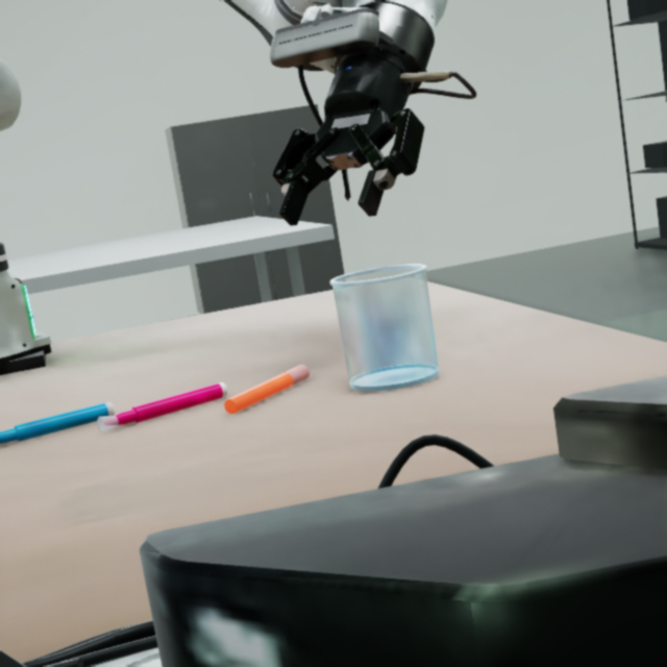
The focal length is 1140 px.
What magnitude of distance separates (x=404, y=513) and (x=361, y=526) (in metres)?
0.018

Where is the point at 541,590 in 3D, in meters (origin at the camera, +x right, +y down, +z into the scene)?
(0.062, 0.076, 0.339)

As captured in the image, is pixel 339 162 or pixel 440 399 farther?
pixel 339 162

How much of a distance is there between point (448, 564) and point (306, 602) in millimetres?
50

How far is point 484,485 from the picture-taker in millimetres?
440

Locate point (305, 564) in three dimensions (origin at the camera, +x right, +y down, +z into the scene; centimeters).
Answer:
(-0.9, 7.8, 38.6)

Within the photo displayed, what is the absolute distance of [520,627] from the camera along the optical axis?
1.116ft

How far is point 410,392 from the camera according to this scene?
98.2 centimetres

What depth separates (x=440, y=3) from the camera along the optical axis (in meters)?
1.144

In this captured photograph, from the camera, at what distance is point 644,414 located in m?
0.420

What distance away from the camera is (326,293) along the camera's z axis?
5.666ft

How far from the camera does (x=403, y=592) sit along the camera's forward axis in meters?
0.356

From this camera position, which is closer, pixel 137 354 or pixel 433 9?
pixel 433 9

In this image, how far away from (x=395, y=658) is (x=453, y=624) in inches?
1.07

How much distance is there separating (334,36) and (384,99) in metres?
0.076

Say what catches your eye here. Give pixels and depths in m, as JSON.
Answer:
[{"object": "orange felt pen", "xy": [274, 384], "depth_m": 1.057}, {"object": "blue felt pen", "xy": [82, 417], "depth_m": 1.060}, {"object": "clear cup", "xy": [400, 344], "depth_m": 0.992}, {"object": "magenta felt pen", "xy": [153, 412], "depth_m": 1.039}]

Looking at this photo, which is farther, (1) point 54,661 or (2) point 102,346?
(2) point 102,346

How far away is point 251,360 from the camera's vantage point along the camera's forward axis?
4.141ft
